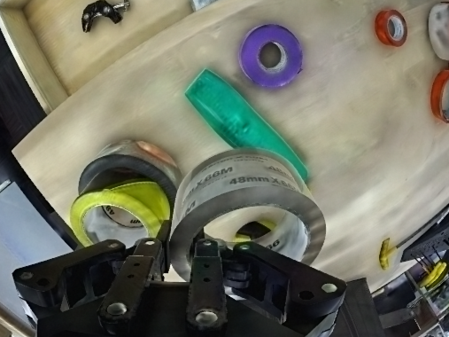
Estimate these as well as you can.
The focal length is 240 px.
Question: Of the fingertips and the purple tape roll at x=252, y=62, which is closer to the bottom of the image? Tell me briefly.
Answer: The fingertips are closer to the bottom edge than the purple tape roll at x=252, y=62.

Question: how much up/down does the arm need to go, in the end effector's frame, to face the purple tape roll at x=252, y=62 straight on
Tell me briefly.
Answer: Target offset 0.15 metres up.

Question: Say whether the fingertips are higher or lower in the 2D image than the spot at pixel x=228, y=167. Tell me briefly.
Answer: In the 2D image, the fingertips appear lower than the spot at pixel x=228, y=167.

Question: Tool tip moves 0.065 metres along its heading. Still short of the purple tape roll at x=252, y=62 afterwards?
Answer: Yes

